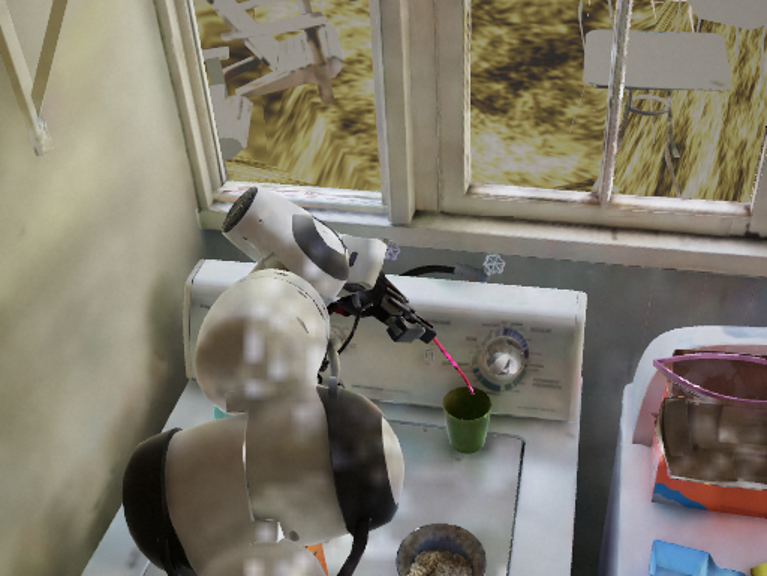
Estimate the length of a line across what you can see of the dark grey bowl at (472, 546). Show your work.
Physical size ~ 11.6 cm
Edges: (398, 549), (483, 549)
Apparent size = 483 - 398 = 85 px
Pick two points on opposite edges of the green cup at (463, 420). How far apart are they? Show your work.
Physical size ~ 6.8 cm
Edges: (445, 420), (489, 420)
Apparent size = 489 - 445 = 44 px
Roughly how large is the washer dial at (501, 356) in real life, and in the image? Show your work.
Physical size ~ 6.0 cm
Edges: (489, 345), (516, 371)
Apparent size = sqrt((516 - 489)**2 + (371 - 345)**2) = 37 px
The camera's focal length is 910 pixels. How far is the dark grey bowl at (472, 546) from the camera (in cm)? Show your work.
Depth = focal length * physical size / apparent size = 910 * 11.6 / 85 = 124.2 cm
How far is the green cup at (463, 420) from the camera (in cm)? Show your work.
Depth = focal length * physical size / apparent size = 910 * 6.8 / 44 = 140.6 cm
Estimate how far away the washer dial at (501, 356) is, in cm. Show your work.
Depth = focal length * physical size / apparent size = 910 * 6.0 / 37 = 147.6 cm
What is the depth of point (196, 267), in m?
1.575
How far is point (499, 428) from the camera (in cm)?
148.0
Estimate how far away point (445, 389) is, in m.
1.488
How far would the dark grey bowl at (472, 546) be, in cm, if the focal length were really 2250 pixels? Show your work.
Depth = focal length * physical size / apparent size = 2250 * 11.6 / 85 = 307.1 cm
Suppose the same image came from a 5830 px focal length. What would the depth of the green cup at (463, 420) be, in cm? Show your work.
Depth = focal length * physical size / apparent size = 5830 * 6.8 / 44 = 901.0 cm
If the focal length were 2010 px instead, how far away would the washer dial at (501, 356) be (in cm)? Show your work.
Depth = focal length * physical size / apparent size = 2010 * 6.0 / 37 = 325.9 cm
